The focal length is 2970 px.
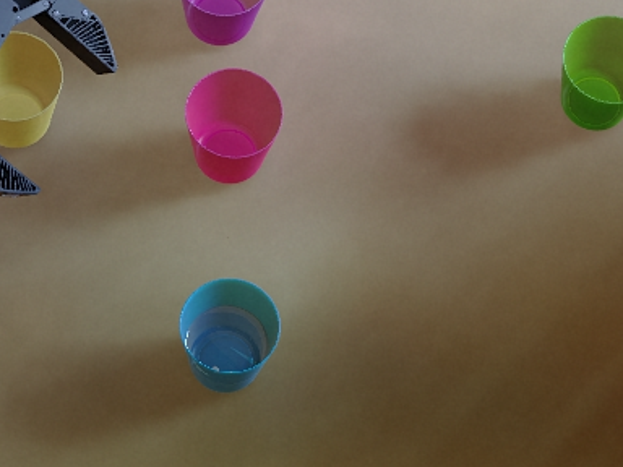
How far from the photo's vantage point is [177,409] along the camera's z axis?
2345mm

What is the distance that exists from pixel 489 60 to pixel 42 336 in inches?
17.40

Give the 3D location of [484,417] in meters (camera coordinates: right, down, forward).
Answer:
(0.137, 0.146, 2.362)

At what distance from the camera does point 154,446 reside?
2.332 metres

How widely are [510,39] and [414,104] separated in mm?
102

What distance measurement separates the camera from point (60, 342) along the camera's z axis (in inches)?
92.82

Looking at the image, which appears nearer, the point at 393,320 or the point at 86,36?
the point at 86,36

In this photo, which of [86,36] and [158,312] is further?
[158,312]

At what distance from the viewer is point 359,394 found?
92.94 inches

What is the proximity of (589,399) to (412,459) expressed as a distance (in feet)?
0.499

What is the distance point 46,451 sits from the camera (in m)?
2.324

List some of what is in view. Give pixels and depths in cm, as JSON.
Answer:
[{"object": "green plastic cup", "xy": [596, 81], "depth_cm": 247.5}, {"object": "pink plastic cup", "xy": [226, 109], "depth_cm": 241.8}, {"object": "blue plastic cup", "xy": [237, 317], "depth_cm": 233.5}]

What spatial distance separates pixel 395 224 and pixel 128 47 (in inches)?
10.48

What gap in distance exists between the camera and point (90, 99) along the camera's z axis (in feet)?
7.993

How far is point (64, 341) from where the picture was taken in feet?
7.737

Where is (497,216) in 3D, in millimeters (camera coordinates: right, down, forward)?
(151, -14, 2426)

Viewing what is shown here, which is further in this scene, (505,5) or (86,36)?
(505,5)

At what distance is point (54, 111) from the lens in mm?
2430
